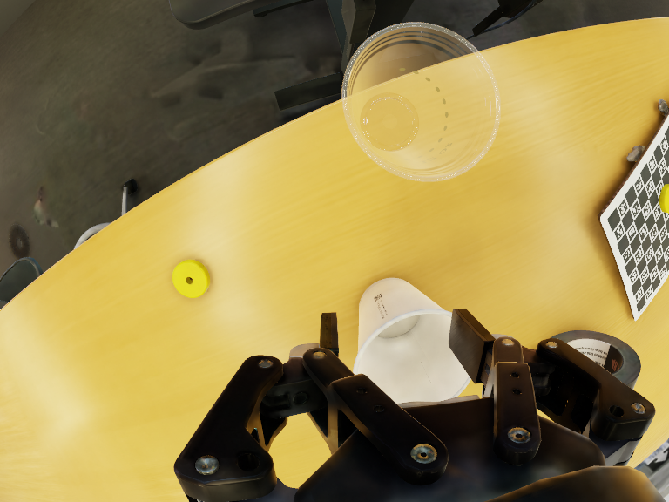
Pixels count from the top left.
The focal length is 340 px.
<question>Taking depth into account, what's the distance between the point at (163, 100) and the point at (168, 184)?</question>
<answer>350 mm</answer>
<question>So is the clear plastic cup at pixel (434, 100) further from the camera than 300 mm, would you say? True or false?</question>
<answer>False</answer>
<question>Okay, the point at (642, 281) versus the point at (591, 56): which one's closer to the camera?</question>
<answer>The point at (591, 56)</answer>
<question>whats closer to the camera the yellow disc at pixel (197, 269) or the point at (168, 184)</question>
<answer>The yellow disc at pixel (197, 269)</answer>
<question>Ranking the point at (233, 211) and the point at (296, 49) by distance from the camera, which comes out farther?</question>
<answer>The point at (296, 49)</answer>
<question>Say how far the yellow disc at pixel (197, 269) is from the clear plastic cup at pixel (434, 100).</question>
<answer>251 mm</answer>
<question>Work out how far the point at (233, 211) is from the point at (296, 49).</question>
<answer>1121 mm</answer>
